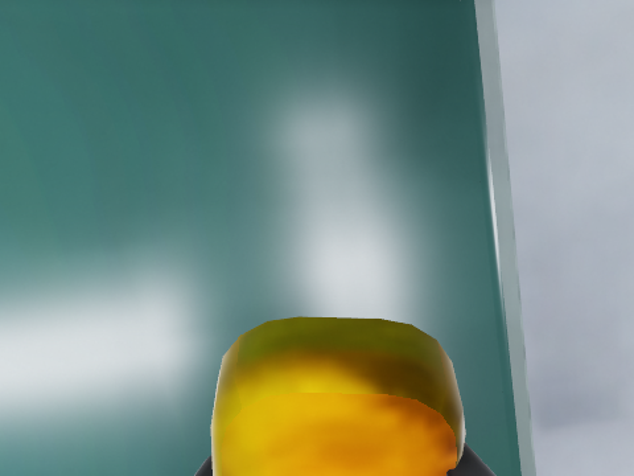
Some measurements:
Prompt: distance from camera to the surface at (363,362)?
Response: 4 in

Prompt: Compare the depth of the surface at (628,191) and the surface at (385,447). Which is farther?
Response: the surface at (628,191)

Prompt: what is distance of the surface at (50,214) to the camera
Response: 6 in

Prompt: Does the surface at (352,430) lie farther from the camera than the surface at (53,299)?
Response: no

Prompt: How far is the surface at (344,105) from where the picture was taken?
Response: 5 in

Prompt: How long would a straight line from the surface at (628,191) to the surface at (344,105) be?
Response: 38 in

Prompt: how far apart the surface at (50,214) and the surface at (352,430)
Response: 3 in

